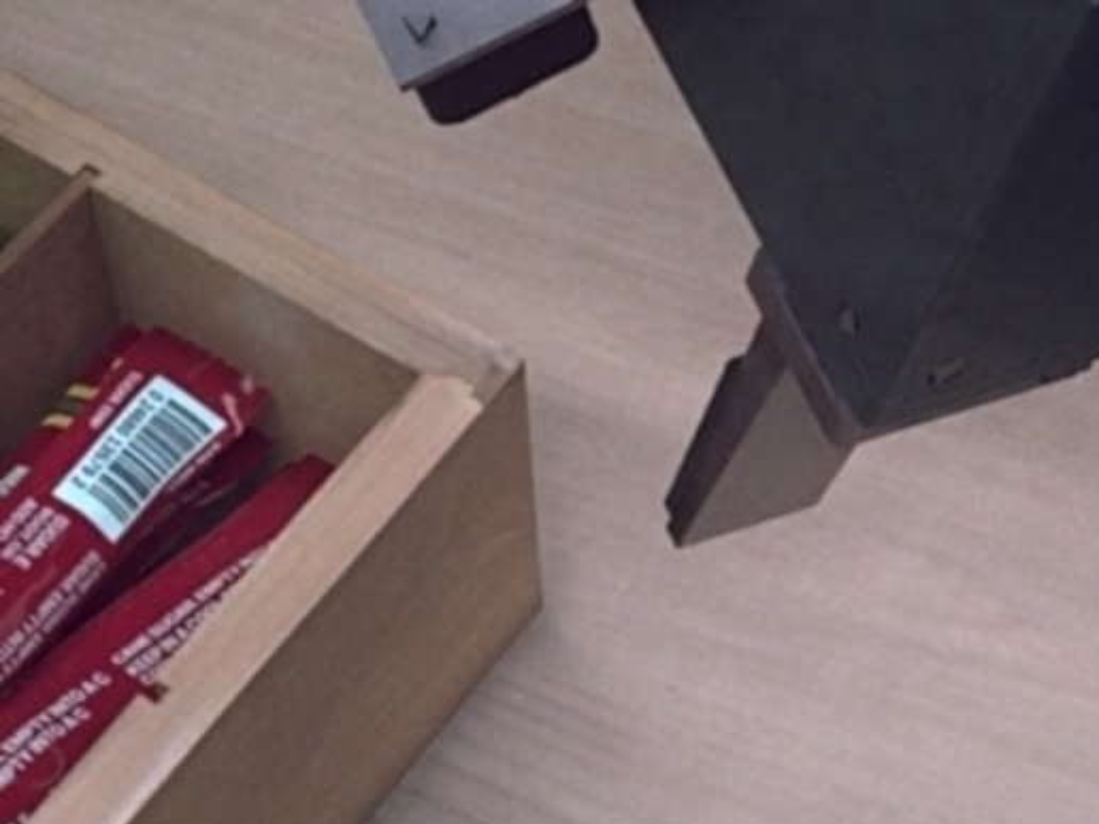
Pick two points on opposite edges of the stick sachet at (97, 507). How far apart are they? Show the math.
Physical size ≈ 2.1 cm
Opposite edges: (40, 456), (136, 542)
Apparent size = sqrt((136 - 40)^2 + (542 - 456)^2) = 129 px
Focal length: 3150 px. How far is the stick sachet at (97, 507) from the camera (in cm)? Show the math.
Depth = focal length * physical size / apparent size = 3150 * 2.1 / 129 = 51.3 cm
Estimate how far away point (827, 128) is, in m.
0.358
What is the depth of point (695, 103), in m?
0.386
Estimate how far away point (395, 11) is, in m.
0.382
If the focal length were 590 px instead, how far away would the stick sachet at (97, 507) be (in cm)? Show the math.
Depth = focal length * physical size / apparent size = 590 * 2.1 / 129 = 9.6 cm
